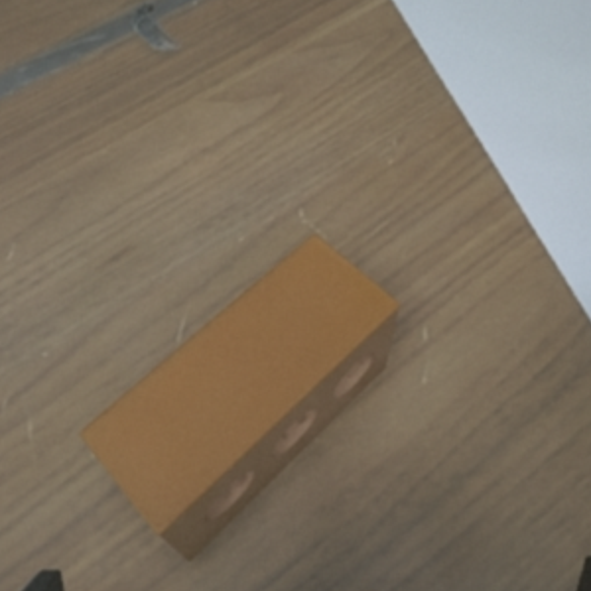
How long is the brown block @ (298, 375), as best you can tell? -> My estimate is 9.8 cm.
